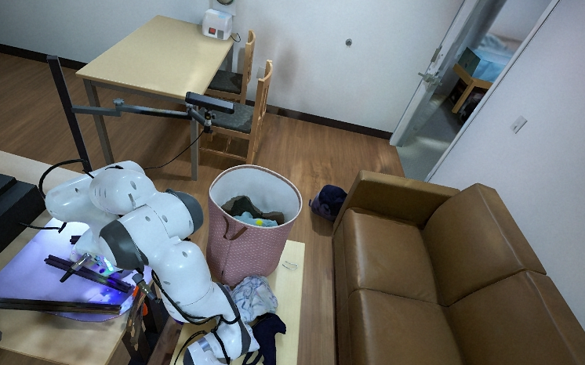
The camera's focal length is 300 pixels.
<question>Please verify whether the lens is less than 2 m from the pink laundry hamper located at column 253, row 254.
(A) Yes
(B) No</question>
<answer>(A) Yes</answer>
<question>Please give distance of the pink laundry hamper located at column 253, row 254 from the spot at column 269, row 188.
(A) 0.2 m
(B) 0.3 m</question>
<answer>(B) 0.3 m</answer>
<question>Tell me the distance between the spot at column 155, row 356 and the backpack located at column 330, row 200.
(A) 0.9 m
(B) 1.4 m</question>
<answer>(B) 1.4 m</answer>
<question>What's the depth to the backpack located at column 330, row 200?
(A) 1.4 m
(B) 2.1 m
(C) 0.9 m
(D) 0.5 m</question>
<answer>(B) 2.1 m</answer>
